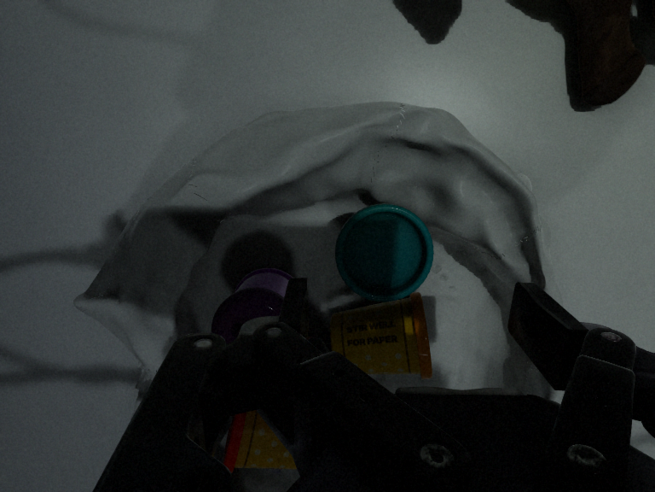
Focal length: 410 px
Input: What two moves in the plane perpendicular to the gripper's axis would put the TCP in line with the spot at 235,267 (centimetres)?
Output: 9.1 centimetres to the left and 2.6 centimetres down
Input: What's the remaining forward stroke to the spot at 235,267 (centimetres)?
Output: About 8.6 centimetres
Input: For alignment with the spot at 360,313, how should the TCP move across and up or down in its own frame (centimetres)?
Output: 1.3 centimetres to the left and 4.6 centimetres down
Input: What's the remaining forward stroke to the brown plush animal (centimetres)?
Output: About 9.4 centimetres
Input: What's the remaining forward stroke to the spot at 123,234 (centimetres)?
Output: About 3.4 centimetres
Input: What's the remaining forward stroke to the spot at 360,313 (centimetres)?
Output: About 6.2 centimetres
